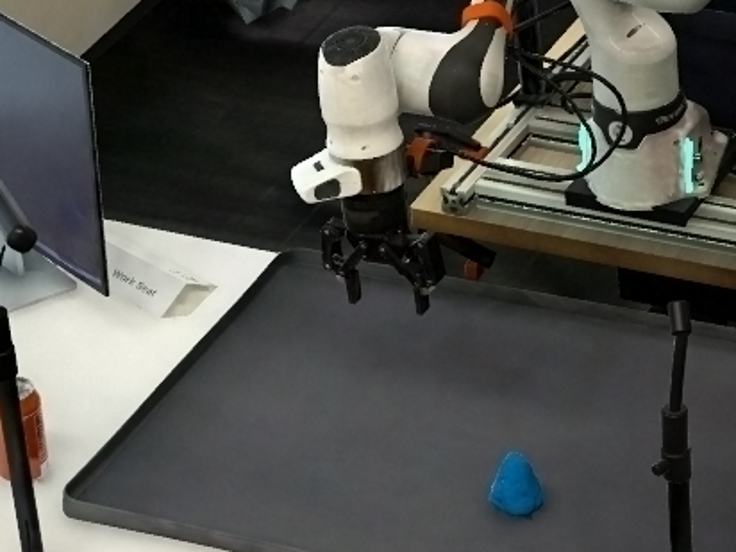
What's the straight distance from the long white block near 168,295 over to pixel 361,397? Tell me briefly. -> Just about 0.35 meters.
For the log: distance between pixel 602,38 and pixel 395,347? Tell me briefly. -> The distance is about 0.48 meters.
If I'm looking through this camera, how far away is the long white block near 168,295? Tell me briefly. -> Its depth is about 4.82 meters.
How far away from the viewer does pixel 361,397 sit? Tell me briefly. -> 4.61 meters, roughly.
I'm wondering how far pixel 486,383 is from pixel 152,549. Tell me briefly. -> Around 0.50 meters, point to point.
Distance of pixel 395,347 from the lens? Tell me briefly. -> 4.70 meters.
